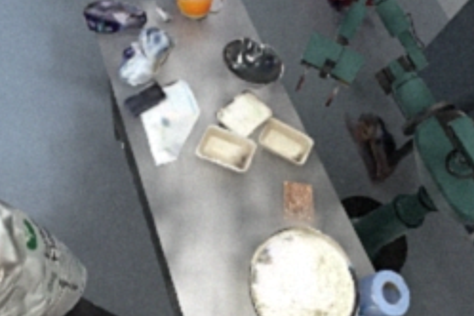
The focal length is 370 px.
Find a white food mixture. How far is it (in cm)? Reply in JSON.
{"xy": [316, 305], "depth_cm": 95.6}
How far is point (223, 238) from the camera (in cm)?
112.3
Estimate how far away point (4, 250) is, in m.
0.724
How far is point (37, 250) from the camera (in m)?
0.862
